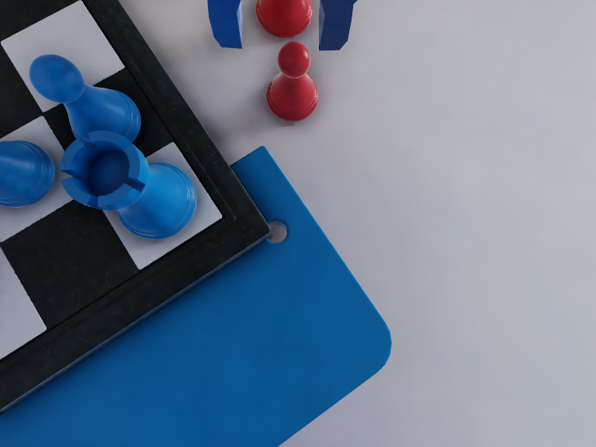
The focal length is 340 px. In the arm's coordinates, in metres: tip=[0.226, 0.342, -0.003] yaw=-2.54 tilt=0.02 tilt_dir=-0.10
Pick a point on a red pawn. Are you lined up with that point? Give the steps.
Red pawn: at (293, 105)
Spot straight below the gripper: (255, 97)
Offset right in the picture ≈ 0.011 m
Offset up in the picture ≈ -0.005 m
Picture right, in the arm's axes = (cos(yaw), sin(yaw)) = (cos(-2.54), sin(-2.54)) = (-0.824, -0.566)
Picture up, in the arm's axes = (-sin(yaw), cos(yaw)) = (0.566, -0.824)
Move = offset right × picture right + offset up × picture up = 0.011 × (-0.824, -0.566) + (-0.005) × (0.566, -0.824) = (-0.012, -0.002) m
New position = tip + move = (0.226, 0.342) + (-0.012, -0.002) = (0.214, 0.340) m
Length of the move = √((-0.012)² + (-0.002)²) = 0.012 m
Lined up (within 0.02 m)? 0.012 < 0.02, so yes
